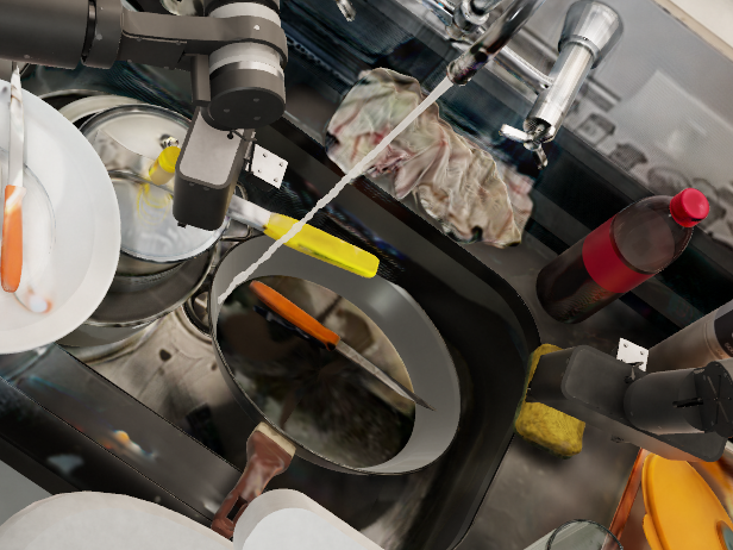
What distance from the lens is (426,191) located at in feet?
5.712

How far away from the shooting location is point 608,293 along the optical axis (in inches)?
67.40

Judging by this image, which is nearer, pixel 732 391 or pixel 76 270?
pixel 732 391

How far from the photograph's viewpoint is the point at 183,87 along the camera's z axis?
5.837 ft

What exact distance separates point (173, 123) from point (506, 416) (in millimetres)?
423

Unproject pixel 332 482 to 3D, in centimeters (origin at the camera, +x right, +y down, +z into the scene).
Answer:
(-3.2, 19.5, 179.7)

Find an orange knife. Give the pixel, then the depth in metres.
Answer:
(11, 213), 1.516 metres

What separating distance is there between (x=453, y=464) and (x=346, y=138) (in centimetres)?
34.1

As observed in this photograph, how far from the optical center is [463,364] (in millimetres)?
1889

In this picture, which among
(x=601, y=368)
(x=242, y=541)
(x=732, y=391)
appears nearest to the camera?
(x=242, y=541)

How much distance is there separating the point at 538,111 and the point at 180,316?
16.93 inches

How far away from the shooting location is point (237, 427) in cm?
177.6

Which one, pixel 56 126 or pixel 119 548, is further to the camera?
pixel 56 126

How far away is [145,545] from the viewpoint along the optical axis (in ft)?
3.100

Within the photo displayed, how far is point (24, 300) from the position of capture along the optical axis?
4.933 ft

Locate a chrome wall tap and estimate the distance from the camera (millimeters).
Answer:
[581,54], 1593 millimeters

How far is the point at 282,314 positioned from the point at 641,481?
1.239 feet

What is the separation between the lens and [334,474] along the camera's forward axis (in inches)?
70.93

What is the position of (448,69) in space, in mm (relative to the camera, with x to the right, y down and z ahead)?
(58, -147, 1369)

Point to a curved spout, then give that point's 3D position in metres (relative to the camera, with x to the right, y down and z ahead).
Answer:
[462,72], at (0.068, -0.144, 1.360)

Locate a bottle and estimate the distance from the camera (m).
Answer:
(599, 276), 1.697 m
